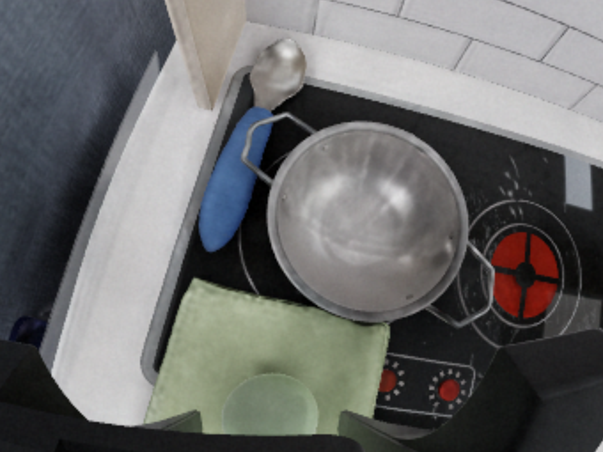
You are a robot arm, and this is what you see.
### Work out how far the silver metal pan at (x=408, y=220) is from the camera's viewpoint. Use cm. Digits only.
22.6

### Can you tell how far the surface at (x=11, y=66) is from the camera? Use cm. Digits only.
20.0

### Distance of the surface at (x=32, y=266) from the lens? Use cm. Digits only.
28.5

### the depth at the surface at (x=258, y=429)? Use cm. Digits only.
15.6

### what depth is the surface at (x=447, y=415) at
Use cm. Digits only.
20.6

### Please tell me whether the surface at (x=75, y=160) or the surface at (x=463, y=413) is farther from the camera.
surface at (x=75, y=160)

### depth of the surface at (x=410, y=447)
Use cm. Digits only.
7.9

